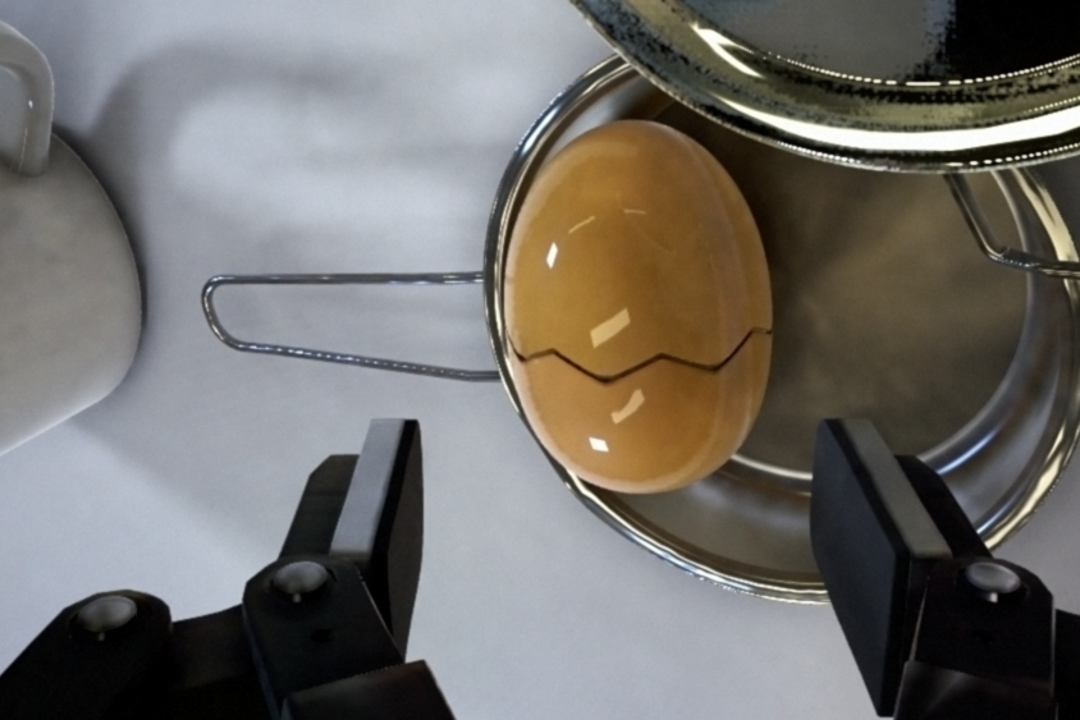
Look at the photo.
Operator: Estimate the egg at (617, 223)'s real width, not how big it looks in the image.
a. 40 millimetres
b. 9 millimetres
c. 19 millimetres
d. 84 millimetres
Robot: a
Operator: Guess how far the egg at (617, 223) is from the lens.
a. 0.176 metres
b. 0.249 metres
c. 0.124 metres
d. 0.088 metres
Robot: a
